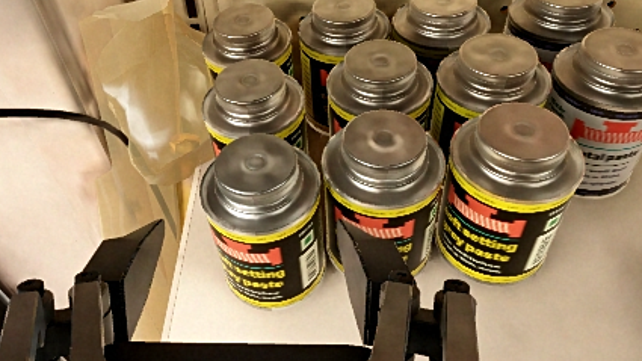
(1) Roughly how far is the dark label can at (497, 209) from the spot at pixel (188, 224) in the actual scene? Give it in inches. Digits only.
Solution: 8.1
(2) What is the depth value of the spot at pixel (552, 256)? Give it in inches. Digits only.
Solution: 13.9
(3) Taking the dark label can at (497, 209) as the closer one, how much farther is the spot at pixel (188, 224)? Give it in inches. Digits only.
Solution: 3.4
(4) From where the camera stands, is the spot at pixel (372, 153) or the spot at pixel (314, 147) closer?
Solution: spot at pixel (372, 153)
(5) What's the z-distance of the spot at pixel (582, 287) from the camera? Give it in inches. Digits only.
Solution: 13.3
